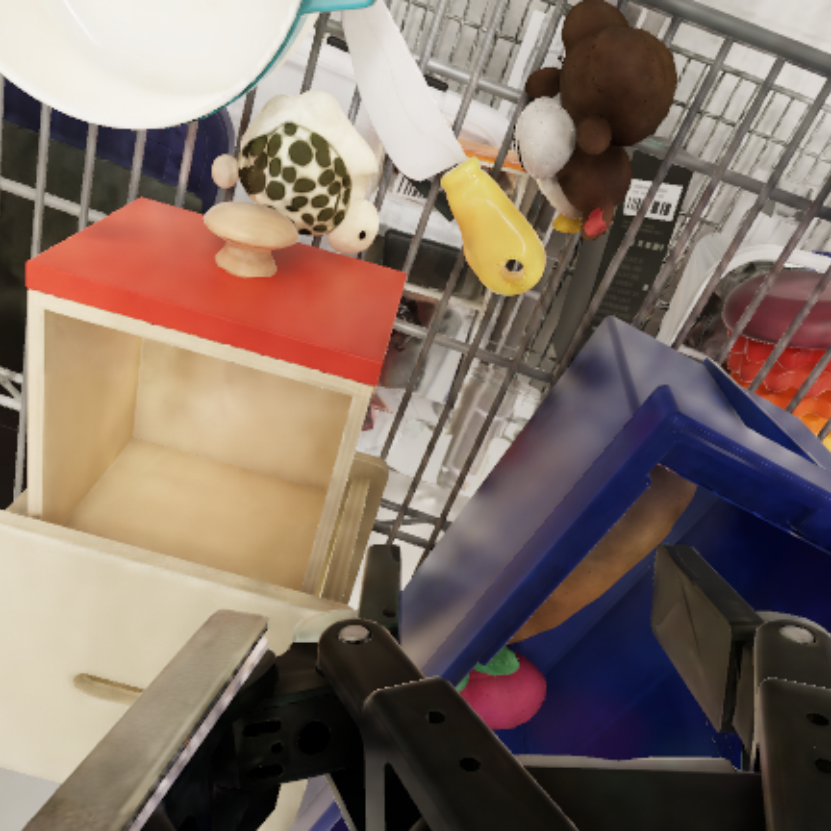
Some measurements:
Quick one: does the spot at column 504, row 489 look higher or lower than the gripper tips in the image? In the image, the spot at column 504, row 489 appears higher than the gripper tips.
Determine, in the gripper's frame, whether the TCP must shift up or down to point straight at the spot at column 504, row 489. Move the gripper down.
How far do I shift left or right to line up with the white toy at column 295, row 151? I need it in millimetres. Estimate: 67 mm left.
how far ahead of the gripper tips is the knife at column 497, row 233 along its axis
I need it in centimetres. Around 13.4 cm forward.
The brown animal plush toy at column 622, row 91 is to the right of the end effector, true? Yep.
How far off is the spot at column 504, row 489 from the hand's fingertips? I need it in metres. The spot at column 504, row 489 is 0.138 m away.
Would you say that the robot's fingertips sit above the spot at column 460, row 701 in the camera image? Yep.
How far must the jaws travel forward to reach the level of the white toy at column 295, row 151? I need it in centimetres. Approximately 12.0 cm.
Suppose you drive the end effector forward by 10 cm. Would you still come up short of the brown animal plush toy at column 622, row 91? Nope.
